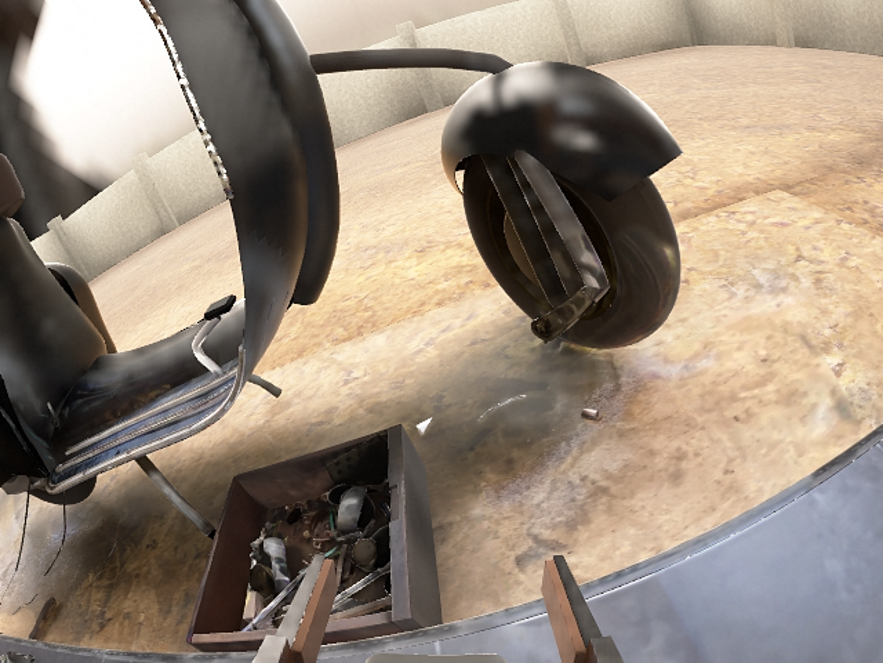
How far left/right, up/down and in/out from the fingertips is point (x=257, y=207)?
left: 18.4 cm, then up: 16.8 cm, then forward: 30.4 cm

What planar move lines the claw up with point (x=396, y=604), no forward motion?
left: 4.3 cm, then down: 21.7 cm

How far is point (x=264, y=147) from the end effector fingertips?
43.0 cm

Along the approach direction, how far is point (x=396, y=604) past the fingertips?
21.9 cm

